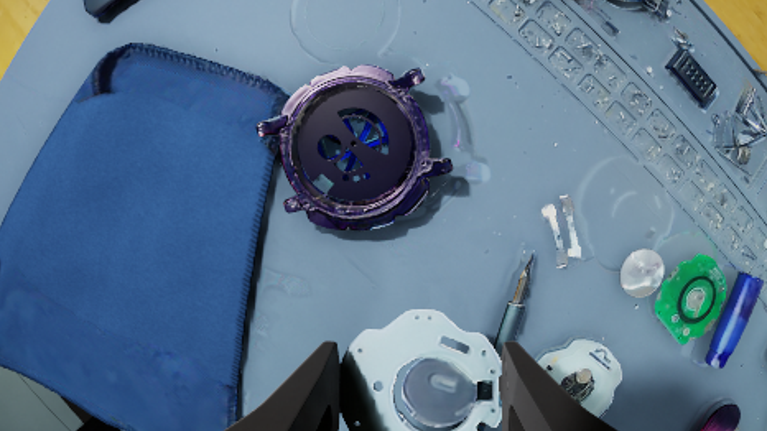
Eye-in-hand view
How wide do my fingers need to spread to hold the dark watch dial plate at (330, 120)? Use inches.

1.5

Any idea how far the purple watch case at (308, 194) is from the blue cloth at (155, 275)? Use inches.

3.0

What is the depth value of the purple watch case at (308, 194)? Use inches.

6.0

